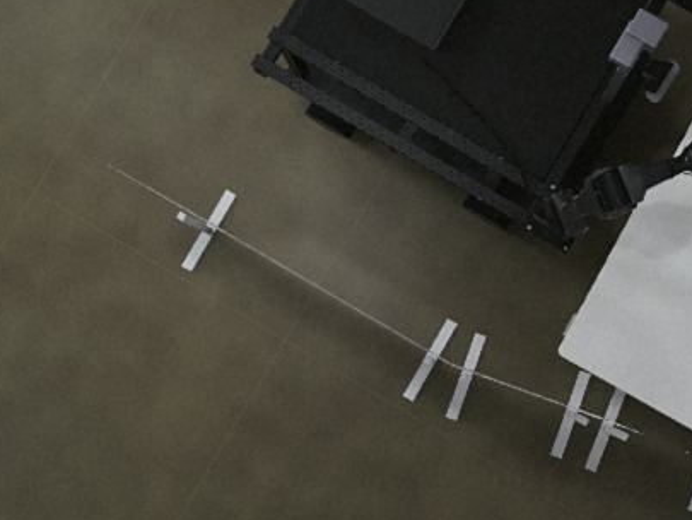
Q: Distance of the surface at <287, 81> from the lens?
A: 3.58 m.
Q: What is the depth value of the surface at <299, 183>?
A: 4.35 m.
Q: Estimate how far from the lens the surface at <378, 235> is.
A: 4.33 m.
Q: I want to know how far the surface at <334, 197> is from the camera.
A: 4.34 m.
Q: What distance separates the surface at <303, 363> from the surface at <299, 183>?
A: 0.49 m.
